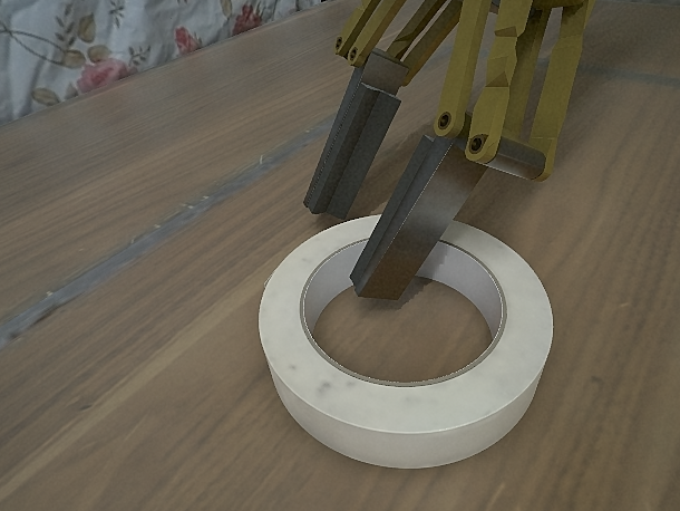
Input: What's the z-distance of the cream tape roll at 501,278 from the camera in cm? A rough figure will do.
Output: 19 cm
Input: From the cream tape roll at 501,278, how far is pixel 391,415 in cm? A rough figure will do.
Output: 8 cm
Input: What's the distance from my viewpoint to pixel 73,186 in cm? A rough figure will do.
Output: 32 cm
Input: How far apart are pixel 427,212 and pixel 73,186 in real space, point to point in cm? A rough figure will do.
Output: 27 cm
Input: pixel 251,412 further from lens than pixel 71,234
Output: no
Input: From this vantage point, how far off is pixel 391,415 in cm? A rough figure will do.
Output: 15 cm
